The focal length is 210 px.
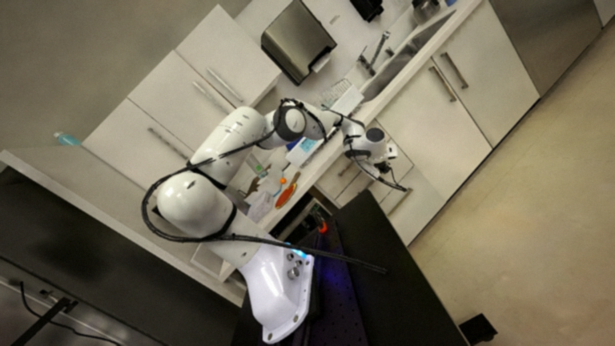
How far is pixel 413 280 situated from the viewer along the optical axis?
37.7 cm

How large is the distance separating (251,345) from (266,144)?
562 mm

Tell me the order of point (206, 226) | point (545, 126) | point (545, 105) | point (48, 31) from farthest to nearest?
point (545, 105) > point (545, 126) > point (48, 31) > point (206, 226)

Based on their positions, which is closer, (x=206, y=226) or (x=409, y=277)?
(x=409, y=277)

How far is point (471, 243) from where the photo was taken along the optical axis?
1135mm

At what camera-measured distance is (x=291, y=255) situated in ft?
1.731

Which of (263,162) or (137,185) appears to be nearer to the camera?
(137,185)

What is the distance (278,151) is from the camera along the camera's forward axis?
162.8 cm

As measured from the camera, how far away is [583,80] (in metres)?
1.304

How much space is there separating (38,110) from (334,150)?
146.1 cm

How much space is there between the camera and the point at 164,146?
1174mm

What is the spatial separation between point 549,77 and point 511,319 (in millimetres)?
1458

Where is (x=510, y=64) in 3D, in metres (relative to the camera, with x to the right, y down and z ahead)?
(1.191, -0.637, 1.244)

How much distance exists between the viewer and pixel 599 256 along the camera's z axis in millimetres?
785

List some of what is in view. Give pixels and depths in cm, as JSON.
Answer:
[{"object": "drawer", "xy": [339, 171], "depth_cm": 112.6}, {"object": "cabinet door", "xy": [142, 156], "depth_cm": 115.9}, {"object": "sink cupboard door", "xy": [455, 141], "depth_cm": 125.4}]

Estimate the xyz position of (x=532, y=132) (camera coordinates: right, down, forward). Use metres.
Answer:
(1.395, -0.250, 1.313)

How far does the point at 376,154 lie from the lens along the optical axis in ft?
2.903

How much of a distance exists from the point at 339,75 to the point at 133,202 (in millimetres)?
1549
